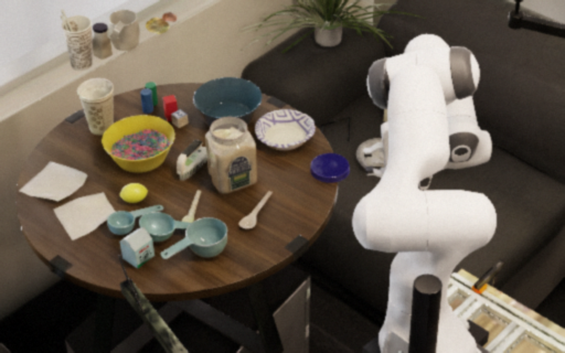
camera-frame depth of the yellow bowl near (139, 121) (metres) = 2.63
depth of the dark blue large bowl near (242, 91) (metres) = 2.75
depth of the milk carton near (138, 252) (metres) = 2.29
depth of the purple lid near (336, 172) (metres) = 2.53
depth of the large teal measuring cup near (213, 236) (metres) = 2.38
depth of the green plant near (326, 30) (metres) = 3.69
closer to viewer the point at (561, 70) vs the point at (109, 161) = point at (109, 161)
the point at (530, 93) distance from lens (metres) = 3.50
